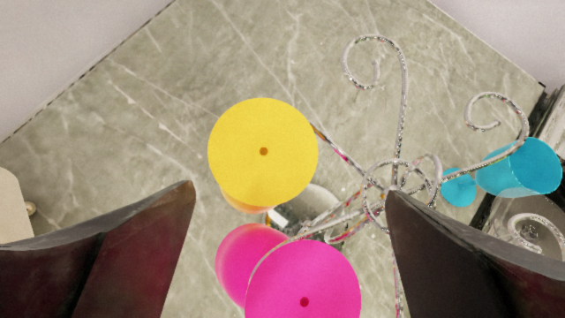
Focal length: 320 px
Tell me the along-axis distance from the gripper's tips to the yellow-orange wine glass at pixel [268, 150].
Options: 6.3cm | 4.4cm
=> 6.3cm
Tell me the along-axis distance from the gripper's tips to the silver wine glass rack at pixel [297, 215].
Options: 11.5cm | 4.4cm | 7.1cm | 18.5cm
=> 18.5cm
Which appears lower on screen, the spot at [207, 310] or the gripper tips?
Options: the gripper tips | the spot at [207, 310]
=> the spot at [207, 310]
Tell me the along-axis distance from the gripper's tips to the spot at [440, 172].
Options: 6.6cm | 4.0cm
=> 4.0cm
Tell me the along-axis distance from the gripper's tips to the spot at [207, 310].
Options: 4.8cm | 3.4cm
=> 4.8cm
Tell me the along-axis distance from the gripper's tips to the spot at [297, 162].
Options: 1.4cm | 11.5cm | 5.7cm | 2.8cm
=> 5.7cm
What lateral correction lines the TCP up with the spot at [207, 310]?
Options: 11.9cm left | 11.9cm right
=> 11.9cm left
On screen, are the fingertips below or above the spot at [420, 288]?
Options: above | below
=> above
